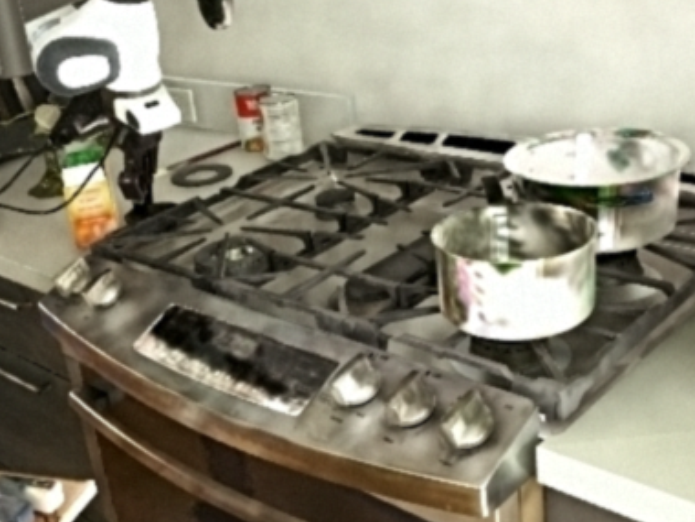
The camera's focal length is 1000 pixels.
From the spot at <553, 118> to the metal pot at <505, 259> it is 45 cm.
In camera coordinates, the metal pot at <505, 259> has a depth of 119 cm.
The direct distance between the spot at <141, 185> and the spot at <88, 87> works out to 24 cm.
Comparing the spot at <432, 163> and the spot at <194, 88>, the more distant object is the spot at <194, 88>.
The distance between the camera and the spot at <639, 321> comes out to 108 cm.
